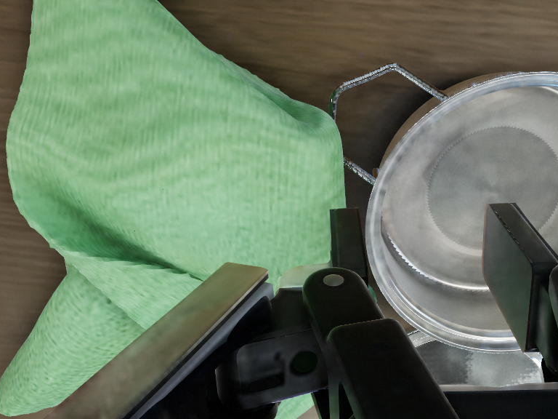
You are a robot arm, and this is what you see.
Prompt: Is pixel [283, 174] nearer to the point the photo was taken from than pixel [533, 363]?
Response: yes

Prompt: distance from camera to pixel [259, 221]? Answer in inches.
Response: 7.3 in

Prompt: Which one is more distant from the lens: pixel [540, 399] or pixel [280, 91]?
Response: pixel [280, 91]

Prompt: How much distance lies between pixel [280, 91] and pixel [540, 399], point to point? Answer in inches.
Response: 5.6 in

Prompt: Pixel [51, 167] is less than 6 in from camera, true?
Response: no

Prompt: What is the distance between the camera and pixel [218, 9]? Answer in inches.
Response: 8.2 in

